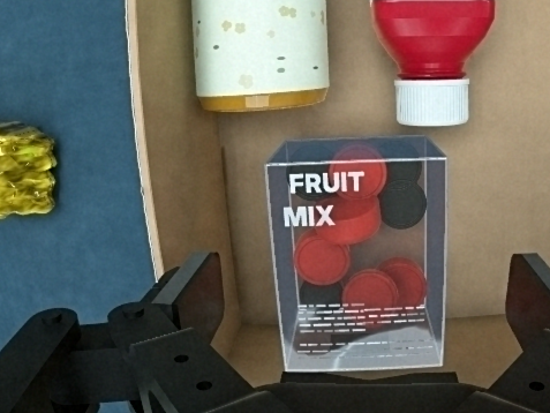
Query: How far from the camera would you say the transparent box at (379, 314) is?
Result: 0.238 m
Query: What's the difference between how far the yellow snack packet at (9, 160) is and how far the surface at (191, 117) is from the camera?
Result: 0.047 m
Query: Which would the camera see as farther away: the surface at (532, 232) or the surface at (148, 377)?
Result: The surface at (532, 232)
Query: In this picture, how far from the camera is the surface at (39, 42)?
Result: 0.305 m
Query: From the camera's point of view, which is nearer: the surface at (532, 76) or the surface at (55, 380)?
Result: The surface at (55, 380)
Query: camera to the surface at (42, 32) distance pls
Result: 0.303 m
